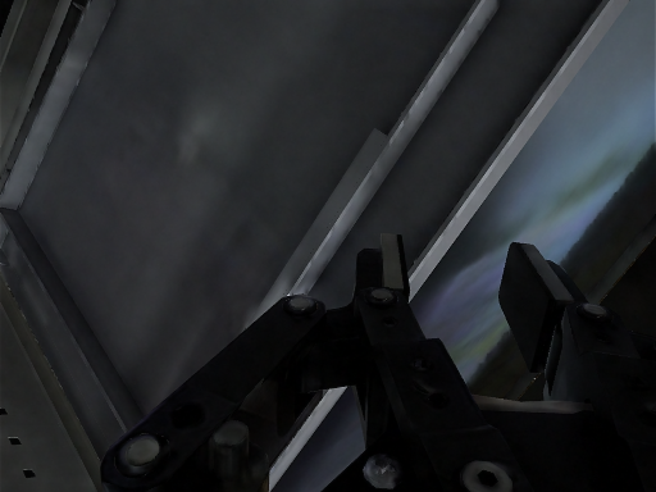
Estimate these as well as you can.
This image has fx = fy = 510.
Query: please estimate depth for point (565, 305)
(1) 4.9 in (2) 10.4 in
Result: (1) 4.9 in
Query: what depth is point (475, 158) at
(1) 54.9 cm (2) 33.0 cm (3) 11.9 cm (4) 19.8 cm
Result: (4) 19.8 cm
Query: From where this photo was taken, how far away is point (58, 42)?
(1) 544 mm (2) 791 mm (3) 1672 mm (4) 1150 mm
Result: (2) 791 mm
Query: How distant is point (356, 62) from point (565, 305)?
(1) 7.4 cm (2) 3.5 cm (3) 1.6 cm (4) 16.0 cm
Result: (4) 16.0 cm
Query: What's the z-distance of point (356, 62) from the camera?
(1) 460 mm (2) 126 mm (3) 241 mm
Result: (3) 241 mm
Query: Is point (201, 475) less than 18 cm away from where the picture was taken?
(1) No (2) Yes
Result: (2) Yes
